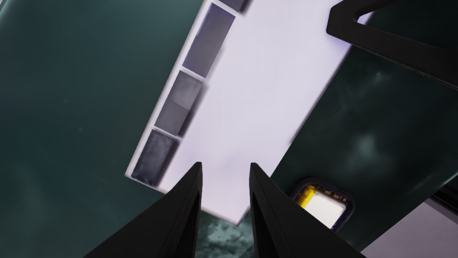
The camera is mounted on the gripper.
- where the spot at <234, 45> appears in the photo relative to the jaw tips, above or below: above
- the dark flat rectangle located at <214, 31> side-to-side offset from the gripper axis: 7 millimetres to the left
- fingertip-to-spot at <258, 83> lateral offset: 21 millimetres to the right
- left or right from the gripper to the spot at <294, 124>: right
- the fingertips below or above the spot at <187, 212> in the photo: above
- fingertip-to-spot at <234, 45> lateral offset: 5 millimetres to the right
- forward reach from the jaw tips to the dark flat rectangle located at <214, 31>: 54 millimetres
